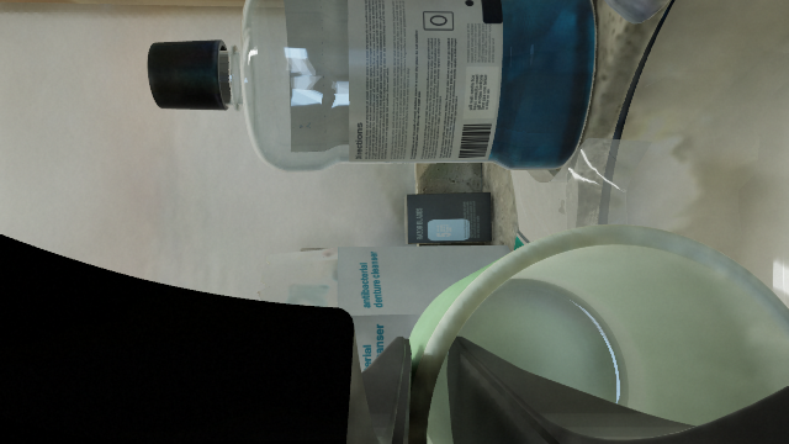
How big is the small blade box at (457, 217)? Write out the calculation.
True size ≈ 8.9 cm
Endpoints: (404, 219), (491, 216)
Size in pixels = √((491 - 404)² + (219 - 216)²) = 87 px
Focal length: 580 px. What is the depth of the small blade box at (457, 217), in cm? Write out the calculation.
Depth = focal length × true size / size in pixels = 580 × 8.9 / 87 = 59.3 cm
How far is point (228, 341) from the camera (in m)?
0.020
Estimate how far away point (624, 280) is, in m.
0.138
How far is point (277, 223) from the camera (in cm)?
62.9
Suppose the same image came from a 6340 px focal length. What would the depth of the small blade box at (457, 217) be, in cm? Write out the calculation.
Depth = focal length × true size / size in pixels = 6340 × 8.9 / 87 = 648.6 cm
